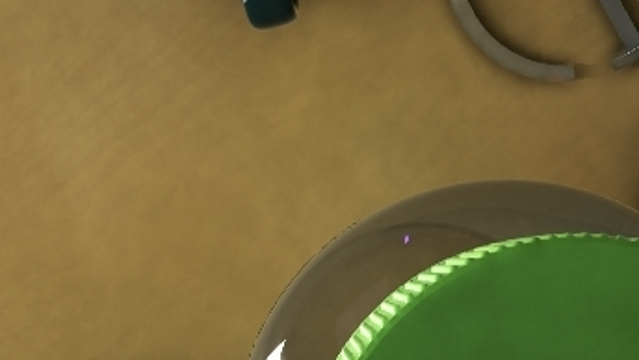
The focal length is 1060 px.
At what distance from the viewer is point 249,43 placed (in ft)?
1.86

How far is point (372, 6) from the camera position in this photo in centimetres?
56.2

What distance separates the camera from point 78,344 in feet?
2.03

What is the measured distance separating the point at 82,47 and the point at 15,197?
0.311 feet

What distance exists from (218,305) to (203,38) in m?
0.15

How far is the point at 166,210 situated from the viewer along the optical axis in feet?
1.95

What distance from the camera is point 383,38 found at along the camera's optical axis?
567mm

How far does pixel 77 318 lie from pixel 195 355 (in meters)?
0.07

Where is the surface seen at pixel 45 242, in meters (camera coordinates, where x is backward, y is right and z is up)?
(-0.601, -0.156, -0.035)

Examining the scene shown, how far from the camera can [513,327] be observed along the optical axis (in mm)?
109

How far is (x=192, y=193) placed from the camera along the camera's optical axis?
0.59 m

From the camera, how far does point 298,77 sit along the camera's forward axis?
57.3 centimetres

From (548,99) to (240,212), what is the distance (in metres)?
0.18

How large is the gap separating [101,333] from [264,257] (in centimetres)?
10.7

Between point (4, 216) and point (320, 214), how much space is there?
0.584 ft

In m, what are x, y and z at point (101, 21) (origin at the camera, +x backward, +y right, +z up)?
(-0.566, -0.116, 0.084)

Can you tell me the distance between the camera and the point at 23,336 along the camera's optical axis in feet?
2.02

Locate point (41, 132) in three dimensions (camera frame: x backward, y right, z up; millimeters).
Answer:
(-583, -153, 26)
